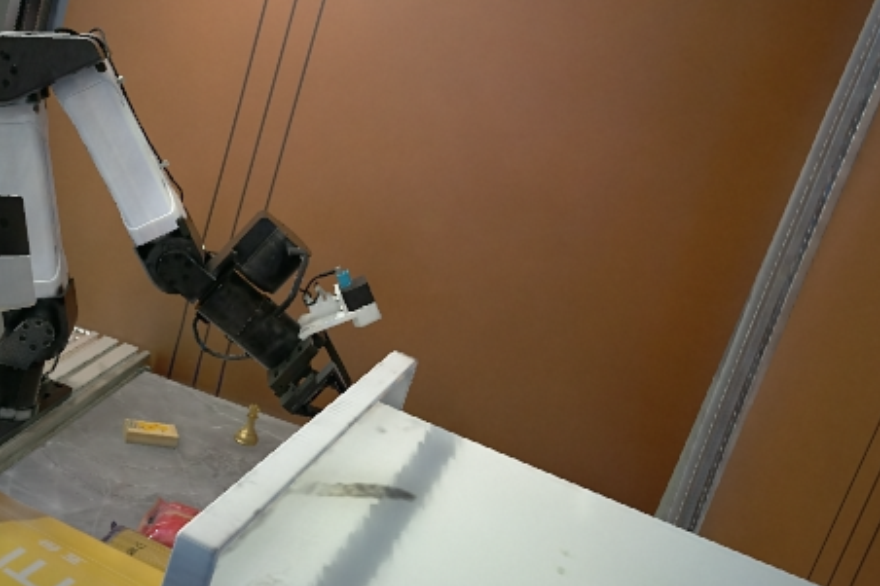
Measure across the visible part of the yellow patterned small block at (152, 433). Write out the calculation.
True size: about 6.1 cm
Edges: (122, 430), (178, 437)
Size in the image = sqrt((178 - 122)^2 + (437 - 430)^2) = 56 px
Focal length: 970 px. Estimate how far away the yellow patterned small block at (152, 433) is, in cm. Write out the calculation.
Depth = focal length * true size / size in the image = 970 * 6.1 / 56 = 105.7 cm
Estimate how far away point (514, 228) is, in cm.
119.5
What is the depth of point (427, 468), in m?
0.372
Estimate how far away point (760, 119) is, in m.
1.131
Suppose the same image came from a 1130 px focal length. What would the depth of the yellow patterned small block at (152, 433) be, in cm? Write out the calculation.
Depth = focal length * true size / size in the image = 1130 * 6.1 / 56 = 123.1 cm
